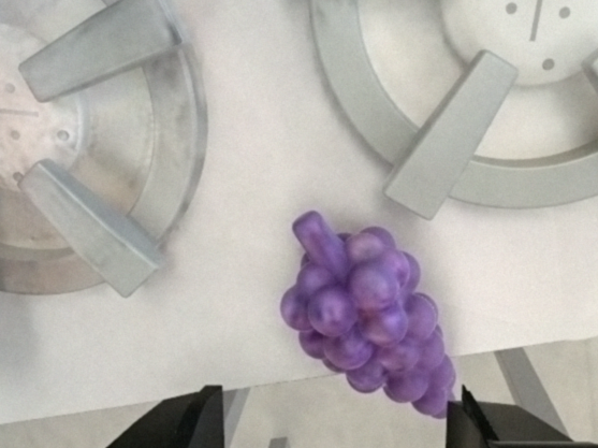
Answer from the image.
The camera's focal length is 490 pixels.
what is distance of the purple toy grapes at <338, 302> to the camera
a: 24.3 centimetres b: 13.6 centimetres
b
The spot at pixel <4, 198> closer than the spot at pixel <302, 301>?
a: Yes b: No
b
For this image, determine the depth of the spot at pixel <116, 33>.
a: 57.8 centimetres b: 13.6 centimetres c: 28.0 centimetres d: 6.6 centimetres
b
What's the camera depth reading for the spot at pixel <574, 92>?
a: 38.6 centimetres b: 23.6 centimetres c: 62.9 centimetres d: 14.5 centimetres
d
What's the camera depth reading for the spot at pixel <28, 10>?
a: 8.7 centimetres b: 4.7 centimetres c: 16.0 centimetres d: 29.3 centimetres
c
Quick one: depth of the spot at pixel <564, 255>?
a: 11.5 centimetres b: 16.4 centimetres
b
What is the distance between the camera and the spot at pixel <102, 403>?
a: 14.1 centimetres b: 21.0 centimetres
b
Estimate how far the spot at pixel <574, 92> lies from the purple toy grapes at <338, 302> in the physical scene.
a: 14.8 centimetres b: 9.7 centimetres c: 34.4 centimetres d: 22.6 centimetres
b
